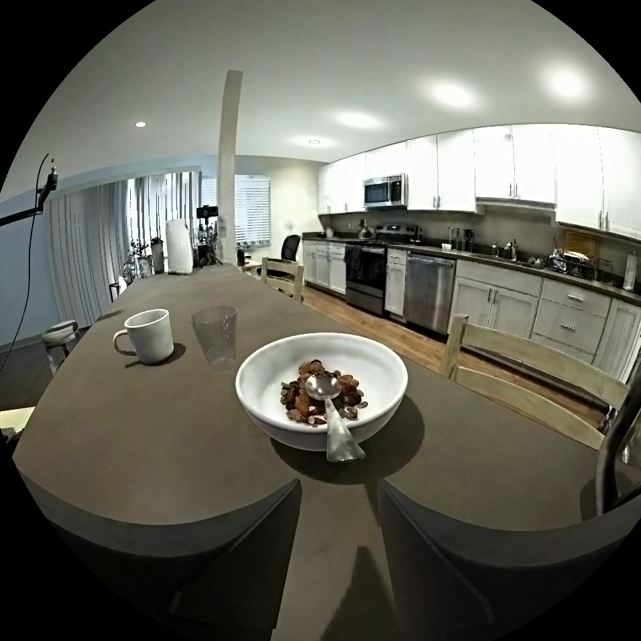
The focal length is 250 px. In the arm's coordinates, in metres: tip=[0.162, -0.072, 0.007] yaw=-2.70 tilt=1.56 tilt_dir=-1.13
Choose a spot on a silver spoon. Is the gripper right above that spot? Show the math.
Silver spoon: at (338, 452)
Going straight down, the gripper lands at: (340, 543)
Error right in the picture ≈ -0.001 m
Error up in the picture ≈ 0.021 m
Picture right, in the arm's axes = (cos(yaw), sin(yaw)) = (cos(-2.70), sin(-2.70)) = (-0.904, -0.427)
Picture up, in the arm's axes = (-sin(yaw), cos(yaw)) = (0.427, -0.904)
Move = error right × picture right + error up × picture up = -0.001 × (-0.904, -0.427) + 0.021 × (0.427, -0.904) = (0.010, -0.019) m
New position = tip + move = (0.162, -0.072) + (0.010, -0.019) = (0.172, -0.091) m
Distance to move = √(0.010² + (-0.019)²) = 0.021 m
Lined up (within 0.02 m)? 0.021 ≥ 0.02, so no
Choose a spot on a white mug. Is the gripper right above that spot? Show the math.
White mug: at (143, 337)
Going straight down, the gripper lands at: (340, 543)
Error right in the picture ≈ -0.324 m
Error up in the picture ≈ 0.221 m
Picture right, in the arm's axes = (cos(yaw), sin(yaw)) = (cos(-2.70), sin(-2.70)) = (-0.904, -0.427)
Picture up, in the arm's axes = (-sin(yaw), cos(yaw)) = (0.427, -0.904)
Move = error right × picture right + error up × picture up = -0.324 × (-0.904, -0.427) + 0.221 × (0.427, -0.904) = (0.387, -0.061) m
New position = tip + move = (0.162, -0.072) + (0.387, -0.061) = (0.549, -0.133) m
Distance to move = √(0.387² + (-0.061)²) = 0.392 m
Lined up (within 0.02 m)? 0.392 ≥ 0.02, so no
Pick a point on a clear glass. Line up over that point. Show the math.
Clear glass: at (211, 326)
Going straight down, the gripper lands at: (340, 543)
Error right in the picture ≈ -0.173 m
Error up in the picture ≈ 0.216 m
Picture right, in the arm's axes = (cos(yaw), sin(yaw)) = (cos(-2.70), sin(-2.70)) = (-0.904, -0.427)
Picture up, in the arm's axes = (-sin(yaw), cos(yaw)) = (0.427, -0.904)
Move = error right × picture right + error up × picture up = -0.173 × (-0.904, -0.427) + 0.216 × (0.427, -0.904) = (0.249, -0.121) m
New position = tip + move = (0.162, -0.072) + (0.249, -0.121) = (0.411, -0.193) m
Distance to move = √(0.249² + (-0.121)²) = 0.277 m
Lined up to begin with (within 0.02 m)? 0.277 ≥ 0.02, so no
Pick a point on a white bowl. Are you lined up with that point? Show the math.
White bowl: at (266, 409)
Going straight down, the gripper lands at: (340, 543)
Error right in the picture ≈ -0.075 m
Error up in the picture ≈ 0.122 m
Picture right, in the arm's axes = (cos(yaw), sin(yaw)) = (cos(-2.70), sin(-2.70)) = (-0.904, -0.427)
Picture up, in the arm's axes = (-sin(yaw), cos(yaw)) = (0.427, -0.904)
Move = error right × picture right + error up × picture up = -0.075 × (-0.904, -0.427) + 0.122 × (0.427, -0.904) = (0.120, -0.078) m
New position = tip + move = (0.162, -0.072) + (0.120, -0.078) = (0.282, -0.150) m
Distance to move = √(0.120² + (-0.078)²) = 0.143 m
Lined up (within 0.02 m)? 0.143 ≥ 0.02, so no
